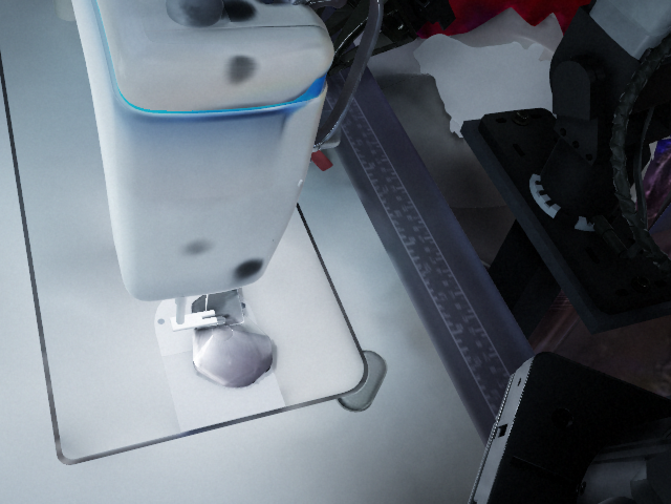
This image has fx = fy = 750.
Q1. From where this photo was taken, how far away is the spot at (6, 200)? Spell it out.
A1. forty-nine centimetres

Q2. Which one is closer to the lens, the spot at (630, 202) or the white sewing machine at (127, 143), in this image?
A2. the white sewing machine at (127, 143)

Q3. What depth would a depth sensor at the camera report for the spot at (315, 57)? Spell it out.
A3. twenty-eight centimetres

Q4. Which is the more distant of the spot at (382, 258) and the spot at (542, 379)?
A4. the spot at (382, 258)

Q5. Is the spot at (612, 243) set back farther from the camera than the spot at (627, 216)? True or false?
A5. true

